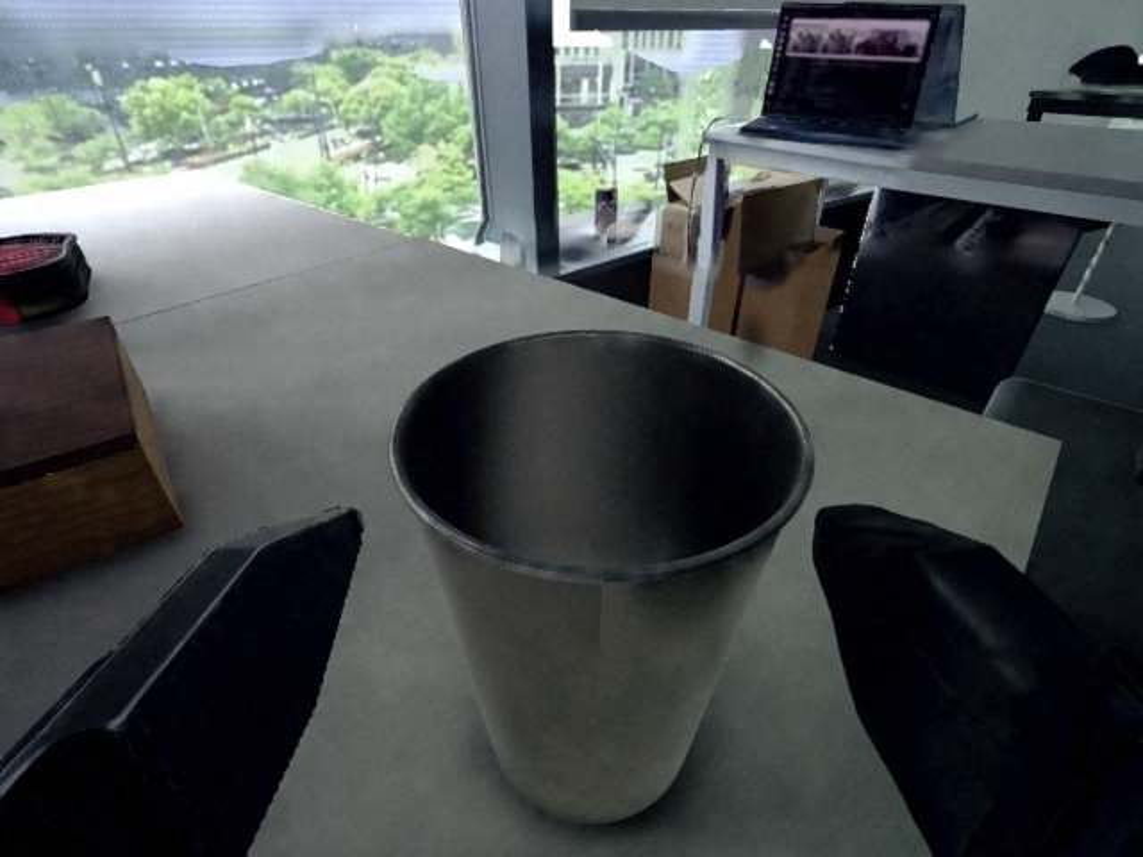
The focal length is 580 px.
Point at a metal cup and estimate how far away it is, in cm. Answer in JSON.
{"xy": [650, 527], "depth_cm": 12.8}
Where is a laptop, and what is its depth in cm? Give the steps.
Pixel: (822, 65)
Edge pixels: (769, 63), (924, 75)
Span in the image = √((924 - 769)² + (75 - 63)²) = 155 px
True span ≈ 29.7 cm
Depth = focal length × true span / span in the image = 580 × 29.7 / 155 = 111.1 cm
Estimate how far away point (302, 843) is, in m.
0.113
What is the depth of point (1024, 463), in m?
0.211
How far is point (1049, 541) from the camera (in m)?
0.585
